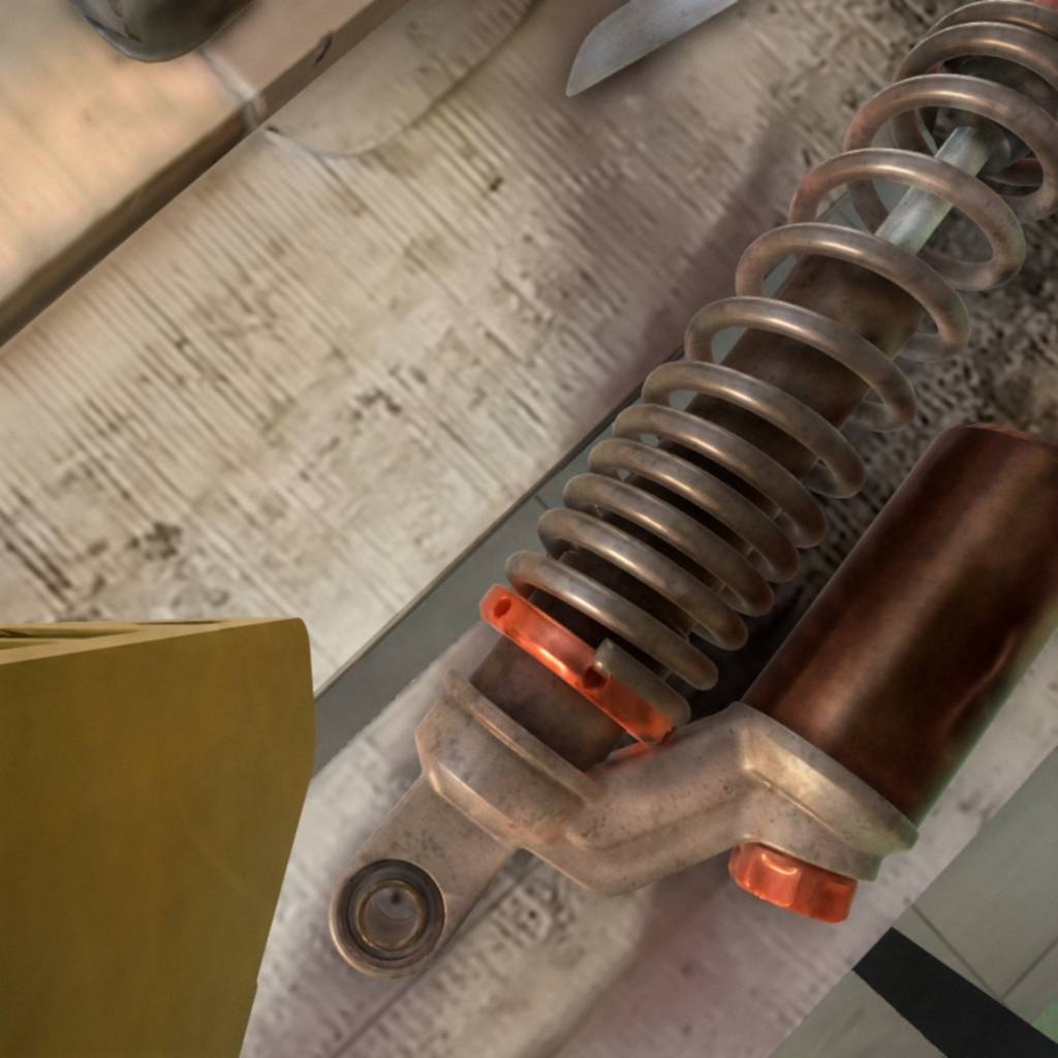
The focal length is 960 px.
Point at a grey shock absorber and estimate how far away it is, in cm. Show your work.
Position in the image: (747, 453)
Opposite edges: (613, 422), (1015, 689)
Apparent span = √((1015 − 613)² + (689 − 422)²) = 483 px
Physical span ≈ 11.2 cm
Distance from the camera = focal length × physical span ÷ apparent span = 960 × 11.2 ÷ 483 = 22.3 cm
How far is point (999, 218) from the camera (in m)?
0.228
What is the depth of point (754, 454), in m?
0.214
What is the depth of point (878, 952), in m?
0.670
